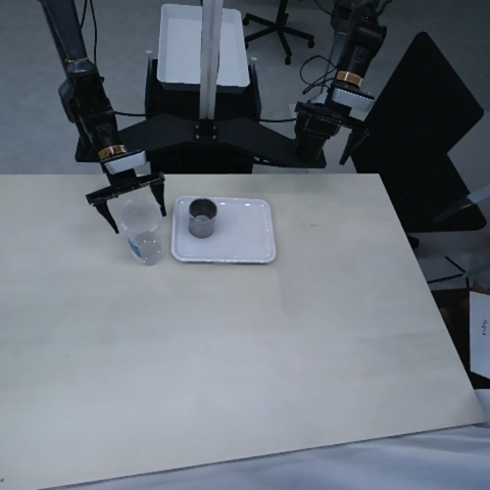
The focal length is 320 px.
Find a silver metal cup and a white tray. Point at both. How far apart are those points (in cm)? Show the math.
Silver metal cup: at (205, 217), depth ~ 82.7 cm
White tray: at (239, 235), depth ~ 83.0 cm
Difference in the image plane ~ 9.8 cm
Depth difference = 83.0 - 82.7 = 0.3 cm
Total distance = sqrt(difference in the image plane**2 + depth difference**2) = sqrt(9.8**2 + 0.3**2) = 9.8 cm
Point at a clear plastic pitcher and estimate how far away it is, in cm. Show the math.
Location: (144, 208)
Edge pixels: (125, 231), (161, 229)
Size in the image = sqrt((161 - 125)**2 + (231 - 229)**2) = 36 px
Real size ~ 7.0 cm
Depth = focal length * real size / size in the image = 320 * 7.0 / 36 = 62.2 cm
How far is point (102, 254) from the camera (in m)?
0.76
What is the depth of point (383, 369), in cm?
71.1
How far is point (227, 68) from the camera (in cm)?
113.3
